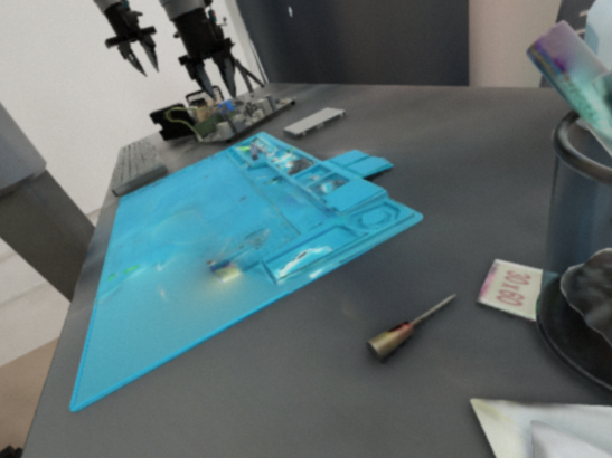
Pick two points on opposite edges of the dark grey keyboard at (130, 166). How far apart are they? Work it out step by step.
Real size ≈ 10.8 cm
Edges: (114, 175), (158, 153)
Apparent size = √((158 - 114)² + (175 - 153)²) = 49 px
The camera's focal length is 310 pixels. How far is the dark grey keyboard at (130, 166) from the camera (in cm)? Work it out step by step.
Distance from the camera = focal length × real size / apparent size = 310 × 10.8 / 49 = 68.3 cm
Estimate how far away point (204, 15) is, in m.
0.601
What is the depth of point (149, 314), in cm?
26.8
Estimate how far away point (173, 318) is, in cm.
25.3
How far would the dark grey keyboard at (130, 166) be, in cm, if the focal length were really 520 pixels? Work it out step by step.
Distance from the camera = focal length × real size / apparent size = 520 × 10.8 / 49 = 114.6 cm
